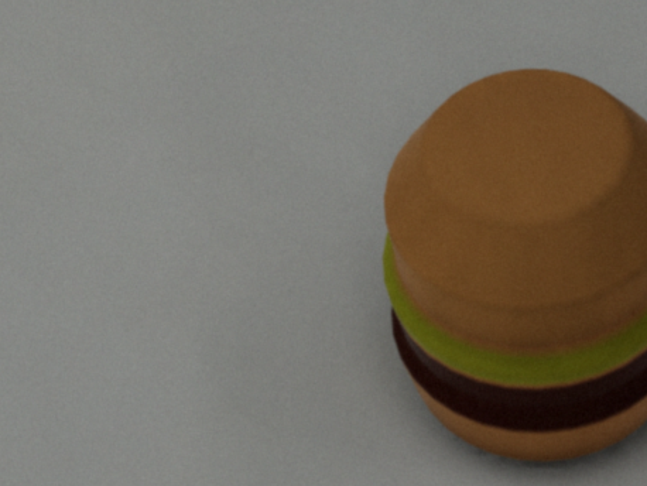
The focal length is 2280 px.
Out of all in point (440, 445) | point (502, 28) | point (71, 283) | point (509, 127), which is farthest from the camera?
point (502, 28)

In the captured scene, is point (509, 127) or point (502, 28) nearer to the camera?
point (509, 127)

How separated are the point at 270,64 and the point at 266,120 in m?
0.016

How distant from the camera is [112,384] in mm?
431

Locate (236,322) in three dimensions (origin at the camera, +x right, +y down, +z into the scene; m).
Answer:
(-0.017, 0.015, 0.436)

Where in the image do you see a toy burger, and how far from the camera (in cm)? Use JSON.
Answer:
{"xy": [514, 338], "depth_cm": 37.8}

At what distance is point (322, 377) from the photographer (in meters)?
0.425

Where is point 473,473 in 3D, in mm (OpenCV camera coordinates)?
(27, 41, 408)

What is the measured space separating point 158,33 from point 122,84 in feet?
0.052

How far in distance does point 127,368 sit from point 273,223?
0.043m

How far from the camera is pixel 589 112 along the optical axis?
37.8cm

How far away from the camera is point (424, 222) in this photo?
1.232 ft

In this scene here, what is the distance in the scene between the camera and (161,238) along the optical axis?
45.3cm

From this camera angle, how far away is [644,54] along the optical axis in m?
0.467

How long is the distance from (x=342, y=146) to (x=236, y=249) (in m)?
0.033

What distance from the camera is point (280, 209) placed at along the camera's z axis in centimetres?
45.3

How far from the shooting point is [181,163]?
46.5 cm

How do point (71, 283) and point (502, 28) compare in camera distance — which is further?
point (502, 28)
